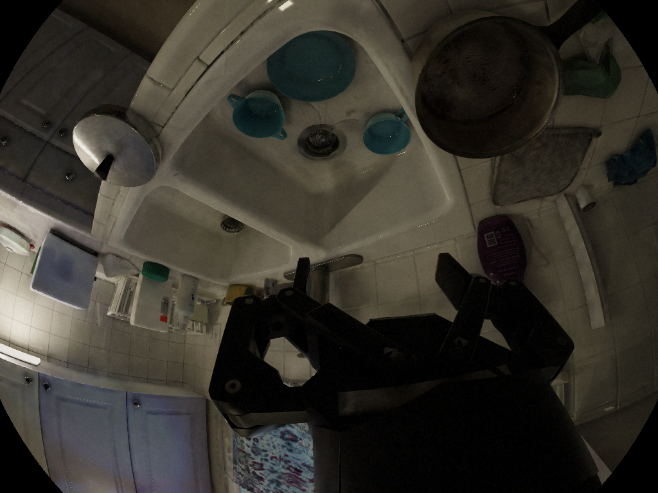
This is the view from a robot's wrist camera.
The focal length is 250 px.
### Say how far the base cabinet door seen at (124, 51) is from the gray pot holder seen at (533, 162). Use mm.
1451 mm.

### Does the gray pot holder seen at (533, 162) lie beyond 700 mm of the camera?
No.

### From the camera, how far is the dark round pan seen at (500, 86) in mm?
193 mm.

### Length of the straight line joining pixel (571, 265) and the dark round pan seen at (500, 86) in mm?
421 mm.

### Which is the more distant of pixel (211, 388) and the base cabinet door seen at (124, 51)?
The base cabinet door seen at (124, 51).

